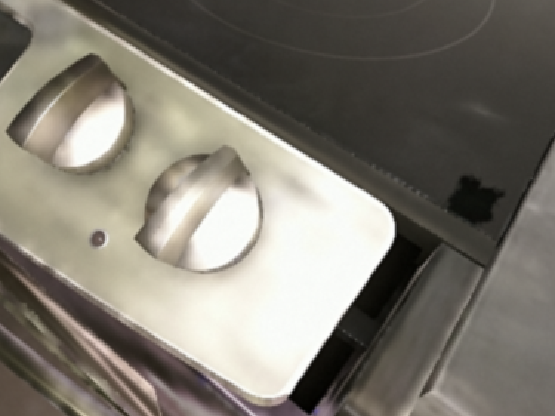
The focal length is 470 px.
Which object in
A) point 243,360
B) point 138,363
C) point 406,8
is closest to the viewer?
point 243,360

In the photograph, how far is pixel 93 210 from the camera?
0.223 metres

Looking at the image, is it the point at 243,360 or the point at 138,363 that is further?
the point at 138,363

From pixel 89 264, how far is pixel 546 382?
0.621ft

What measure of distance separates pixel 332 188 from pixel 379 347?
0.227 feet

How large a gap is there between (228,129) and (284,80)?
47 mm

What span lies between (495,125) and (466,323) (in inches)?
4.61

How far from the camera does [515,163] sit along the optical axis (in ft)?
0.771

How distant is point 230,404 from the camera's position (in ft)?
0.862

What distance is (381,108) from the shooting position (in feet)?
0.800

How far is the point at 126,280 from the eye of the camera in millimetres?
214

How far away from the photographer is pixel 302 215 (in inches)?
8.20

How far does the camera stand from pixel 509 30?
30.1 cm

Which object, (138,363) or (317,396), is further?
(138,363)

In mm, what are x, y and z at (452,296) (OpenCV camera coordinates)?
(67, 34, 189)

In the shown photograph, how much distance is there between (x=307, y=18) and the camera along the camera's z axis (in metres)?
0.280

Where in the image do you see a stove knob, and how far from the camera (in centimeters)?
(80, 116), 21.4 centimeters

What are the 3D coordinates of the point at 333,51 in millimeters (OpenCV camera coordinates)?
(31, -89, 266)
